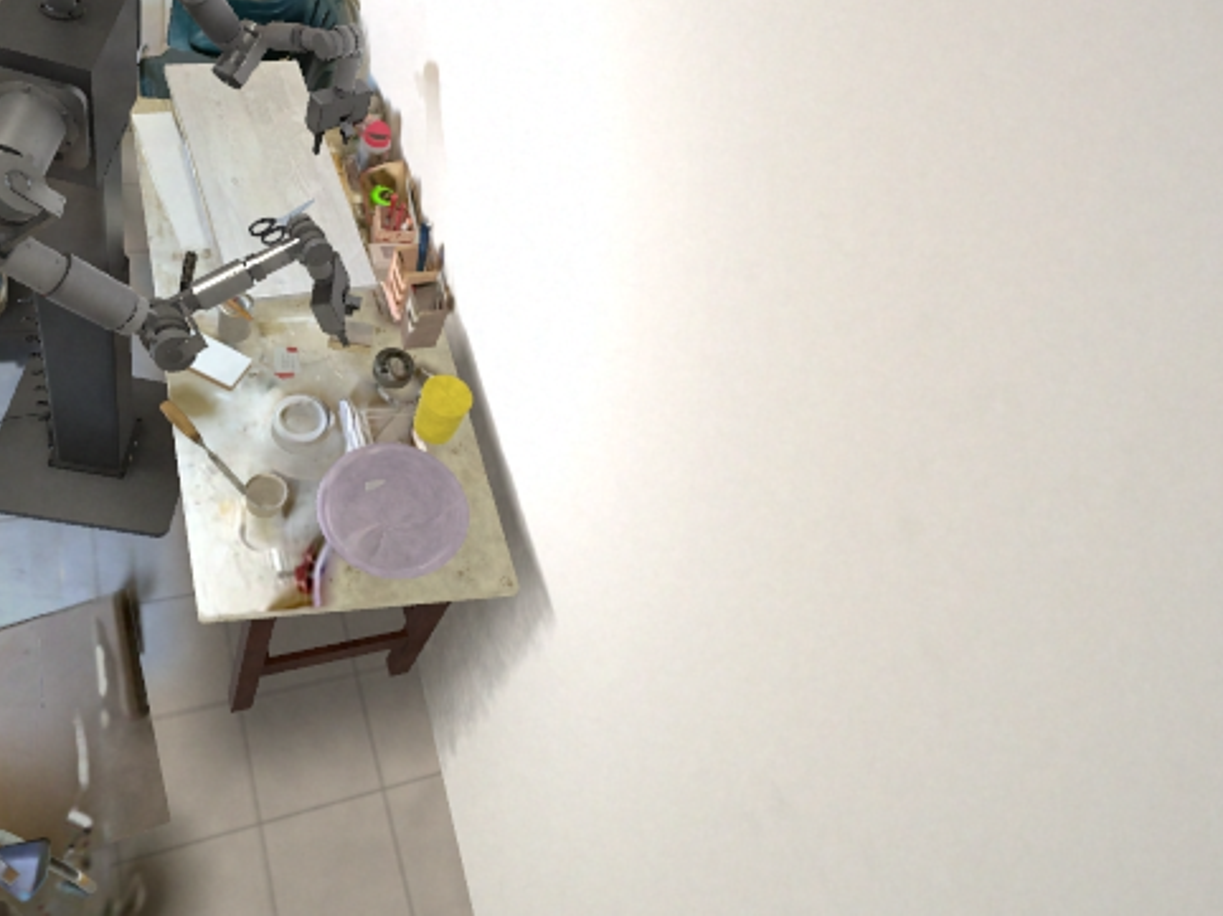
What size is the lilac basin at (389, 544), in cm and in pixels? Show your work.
True size ≈ 29.1 cm
Edge pixels: (317, 510), (468, 510)
Apparent size = 468 - 317 = 151 px
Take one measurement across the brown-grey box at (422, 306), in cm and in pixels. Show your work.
True size ≈ 15.0 cm
Edge pixels: (419, 282), (427, 347)
Apparent size = √((427 - 419)² + (347 - 282)²) = 65 px
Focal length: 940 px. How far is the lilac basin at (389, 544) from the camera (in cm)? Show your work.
Distance from the camera = focal length × true size / apparent size = 940 × 29.1 / 151 = 181.2 cm
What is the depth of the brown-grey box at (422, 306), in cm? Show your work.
Distance from the camera = focal length × true size / apparent size = 940 × 15.0 / 65 = 216.9 cm
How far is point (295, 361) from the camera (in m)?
2.026
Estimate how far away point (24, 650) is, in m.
2.265
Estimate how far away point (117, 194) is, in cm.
191.0
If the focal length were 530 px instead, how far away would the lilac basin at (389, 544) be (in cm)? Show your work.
Distance from the camera = focal length × true size / apparent size = 530 × 29.1 / 151 = 102.1 cm
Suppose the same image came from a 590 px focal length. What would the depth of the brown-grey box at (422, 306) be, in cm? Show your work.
Distance from the camera = focal length × true size / apparent size = 590 × 15.0 / 65 = 136.2 cm
